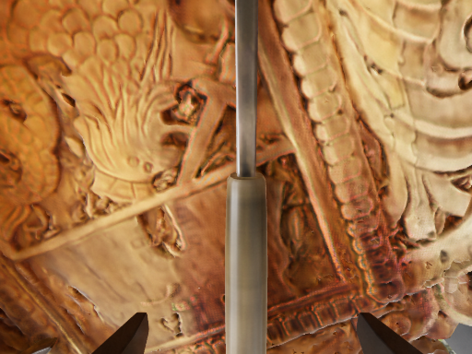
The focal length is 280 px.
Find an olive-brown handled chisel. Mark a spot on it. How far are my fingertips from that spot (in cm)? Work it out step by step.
Where the fingertips would meet: pixel (252, 322), depth ≈ 11.8 cm
Olive-brown handled chisel: pixel (241, 189), depth ≈ 12.0 cm
Ahead = object depth − fingertip depth = 12.0 − 11.8 = 0.2 cm
Right of the fingertips ≈ -0.4 cm
Down from the fingertips ≈ -5.5 cm
Straight-line distance = √(ahead² + right² + down²) = √(0.2² + (-0.4)² + (-5.5)²) = 5.5 cm
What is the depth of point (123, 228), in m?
0.142
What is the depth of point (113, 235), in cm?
14.3
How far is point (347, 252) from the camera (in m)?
0.151
